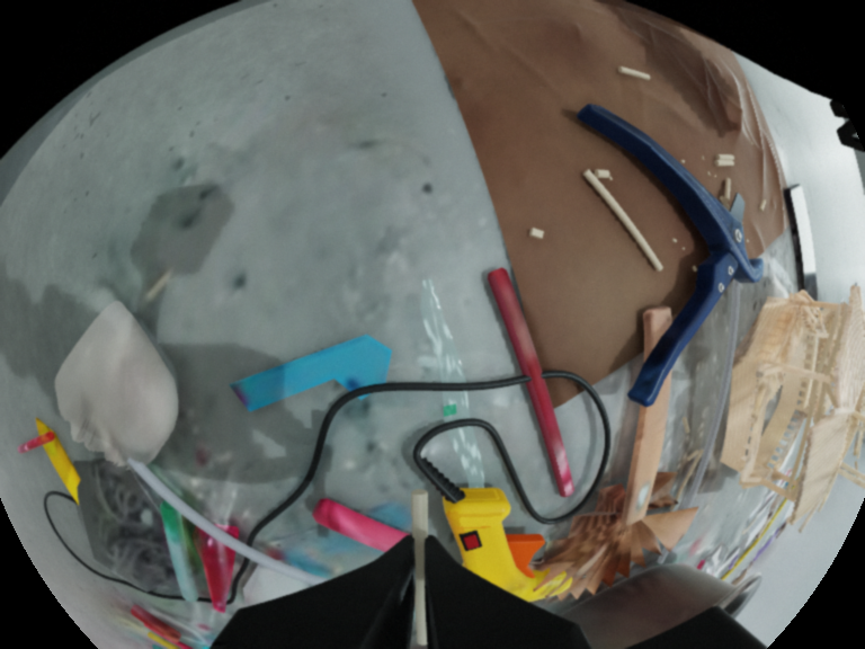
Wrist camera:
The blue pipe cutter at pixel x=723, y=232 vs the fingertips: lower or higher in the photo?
Higher
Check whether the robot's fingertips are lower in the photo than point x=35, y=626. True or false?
False
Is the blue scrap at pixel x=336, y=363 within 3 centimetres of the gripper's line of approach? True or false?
False
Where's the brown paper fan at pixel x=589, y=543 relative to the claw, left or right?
Right
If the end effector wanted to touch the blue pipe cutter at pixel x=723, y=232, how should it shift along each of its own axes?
19.0 centimetres to the right / 13.8 centimetres up / 4.0 centimetres forward
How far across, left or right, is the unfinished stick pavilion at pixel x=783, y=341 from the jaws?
28.5 centimetres to the right
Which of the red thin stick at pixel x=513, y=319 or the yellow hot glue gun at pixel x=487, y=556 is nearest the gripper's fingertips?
The yellow hot glue gun
